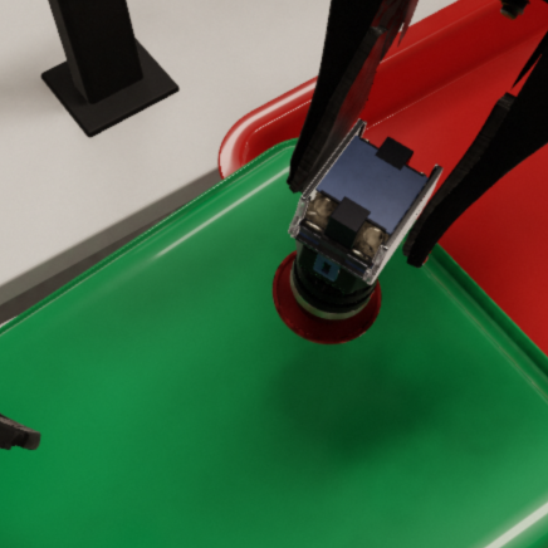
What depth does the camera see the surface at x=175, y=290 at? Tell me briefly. Somewhere near 44.1 centimetres.
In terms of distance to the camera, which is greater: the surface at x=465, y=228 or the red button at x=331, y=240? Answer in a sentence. The surface at x=465, y=228 is the more distant one.
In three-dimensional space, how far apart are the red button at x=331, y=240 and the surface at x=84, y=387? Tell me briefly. Approximately 17.5 centimetres.
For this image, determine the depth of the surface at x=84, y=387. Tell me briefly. Depth: 42.3 centimetres.
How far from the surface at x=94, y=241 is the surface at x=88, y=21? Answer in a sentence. It's about 11.4 centimetres.
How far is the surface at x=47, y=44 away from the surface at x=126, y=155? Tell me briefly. Around 10.6 centimetres.
